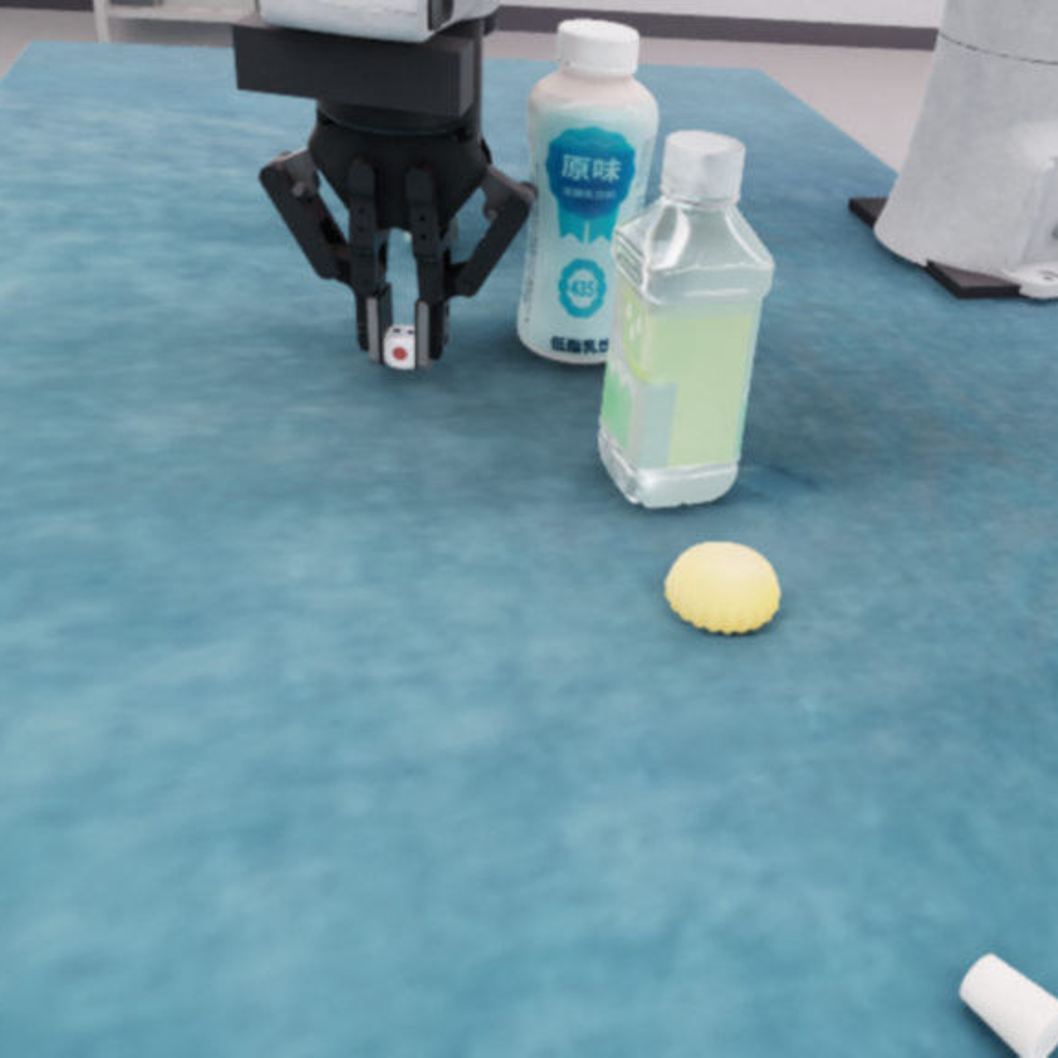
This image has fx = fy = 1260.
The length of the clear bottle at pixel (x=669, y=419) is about 136 millimeters.
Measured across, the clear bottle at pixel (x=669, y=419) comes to 67 millimeters.
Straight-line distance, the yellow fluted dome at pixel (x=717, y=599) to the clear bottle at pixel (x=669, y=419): 93 millimeters.
